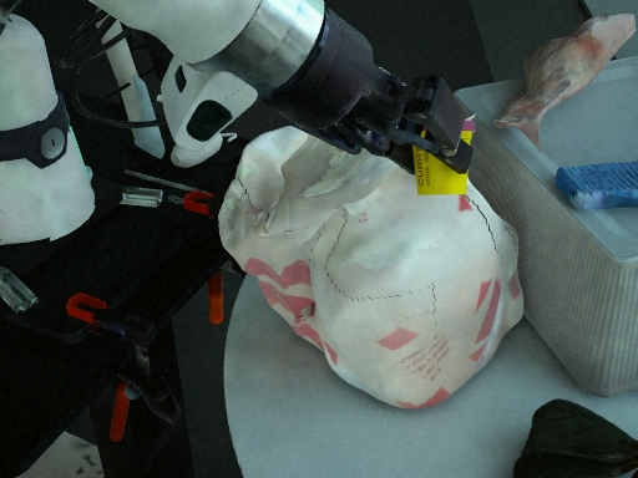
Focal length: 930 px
What's the camera's distance to the blue rectangular slab located at x=599, y=193? Reply in plain English. Answer: The camera is 87.6 cm from the blue rectangular slab located at x=599, y=193.
Which is the far one, the spot at pixel x=239, y=412 or the spot at pixel x=106, y=24? Reply in plain English. Answer: The spot at pixel x=239, y=412 is farther.
Find the depth of the spot at pixel x=15, y=426. Reply in plain English. Answer: Depth: 89.9 cm.
Range to the spot at pixel x=196, y=181? Reply in plain English. Answer: It's 123.5 cm away.
Please report the distance between the lens and the spot at pixel x=160, y=423. Reply in plain English. Answer: Maybe 124.2 cm.
